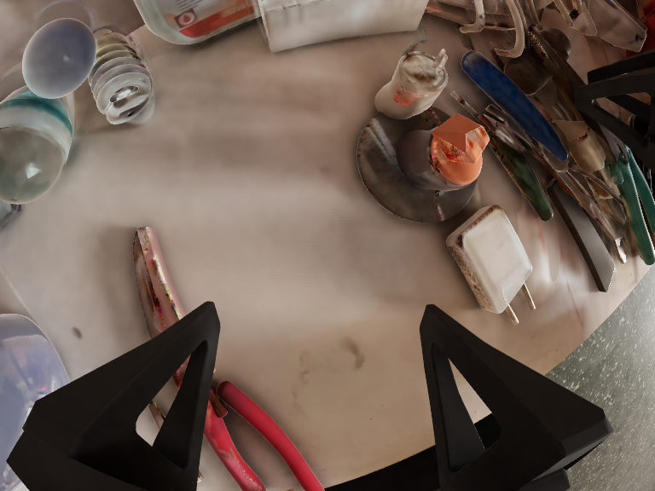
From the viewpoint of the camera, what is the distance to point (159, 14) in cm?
13.5

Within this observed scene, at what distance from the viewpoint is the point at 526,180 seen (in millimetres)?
173

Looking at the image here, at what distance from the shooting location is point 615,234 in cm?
18.1

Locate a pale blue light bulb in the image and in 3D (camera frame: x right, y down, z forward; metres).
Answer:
(52,60), at (-0.169, -0.114, 0.099)

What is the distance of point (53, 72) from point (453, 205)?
0.909 feet

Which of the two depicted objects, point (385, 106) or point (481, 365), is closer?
point (481, 365)

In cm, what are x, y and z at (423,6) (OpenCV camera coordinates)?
(7.1, -17.8, 16.2)

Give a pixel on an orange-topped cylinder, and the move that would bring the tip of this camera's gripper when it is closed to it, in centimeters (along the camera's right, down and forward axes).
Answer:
[443, 176], offset (6.3, -6.3, 3.5)

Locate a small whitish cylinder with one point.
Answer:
(405, 101)

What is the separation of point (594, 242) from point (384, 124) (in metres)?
0.205

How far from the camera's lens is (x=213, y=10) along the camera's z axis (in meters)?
0.156

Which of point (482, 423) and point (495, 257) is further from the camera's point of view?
point (482, 423)

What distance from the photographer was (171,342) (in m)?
0.072

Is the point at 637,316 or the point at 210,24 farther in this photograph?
the point at 637,316

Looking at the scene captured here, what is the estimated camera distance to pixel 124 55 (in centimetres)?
14.8

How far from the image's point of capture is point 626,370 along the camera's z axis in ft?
1.895

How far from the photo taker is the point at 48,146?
135 millimetres

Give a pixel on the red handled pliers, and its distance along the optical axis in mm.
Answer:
(221, 442), 159 mm

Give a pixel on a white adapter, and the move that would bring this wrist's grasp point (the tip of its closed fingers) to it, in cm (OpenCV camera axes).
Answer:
(489, 242), offset (10.4, -2.9, 5.5)

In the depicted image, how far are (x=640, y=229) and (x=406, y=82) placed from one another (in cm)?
22.8

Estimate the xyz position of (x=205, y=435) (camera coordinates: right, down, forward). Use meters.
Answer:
(-0.081, 0.127, 0.158)

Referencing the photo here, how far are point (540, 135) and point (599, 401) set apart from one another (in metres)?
1.022
